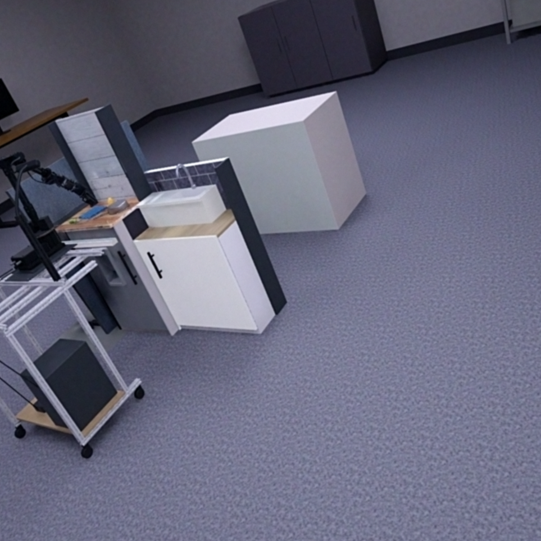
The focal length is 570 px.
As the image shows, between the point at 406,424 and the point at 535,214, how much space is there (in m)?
1.240

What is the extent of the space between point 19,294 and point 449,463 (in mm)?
1579

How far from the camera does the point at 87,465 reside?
2.025m

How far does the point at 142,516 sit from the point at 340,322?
1000 mm

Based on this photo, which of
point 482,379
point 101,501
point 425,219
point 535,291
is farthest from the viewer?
point 425,219

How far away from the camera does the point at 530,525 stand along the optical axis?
130.5 centimetres

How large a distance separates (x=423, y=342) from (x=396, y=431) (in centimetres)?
40.3

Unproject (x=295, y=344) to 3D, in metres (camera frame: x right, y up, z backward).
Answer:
(0.097, -0.288, -2.216)

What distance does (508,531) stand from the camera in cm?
131.1

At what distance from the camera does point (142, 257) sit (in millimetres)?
2433

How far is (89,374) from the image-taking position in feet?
6.841

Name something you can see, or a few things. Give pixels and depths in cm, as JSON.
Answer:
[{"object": "white cabinet", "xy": [205, 292], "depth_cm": 235.8}]

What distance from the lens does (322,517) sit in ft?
4.958

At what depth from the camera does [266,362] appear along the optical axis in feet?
7.155

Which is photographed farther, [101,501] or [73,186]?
[73,186]

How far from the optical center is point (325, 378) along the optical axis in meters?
1.983

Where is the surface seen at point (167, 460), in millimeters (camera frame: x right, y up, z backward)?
(-348, -640, -1904)

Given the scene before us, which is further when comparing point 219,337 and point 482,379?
point 219,337
